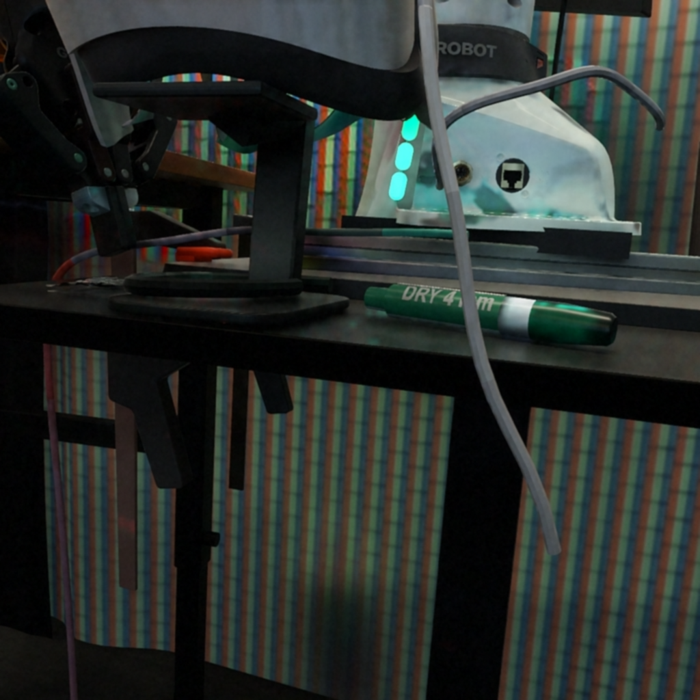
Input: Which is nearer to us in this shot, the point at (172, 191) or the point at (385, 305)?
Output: the point at (385, 305)
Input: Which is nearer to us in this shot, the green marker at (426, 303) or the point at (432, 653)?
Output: the green marker at (426, 303)
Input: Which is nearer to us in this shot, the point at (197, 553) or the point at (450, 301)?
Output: the point at (450, 301)
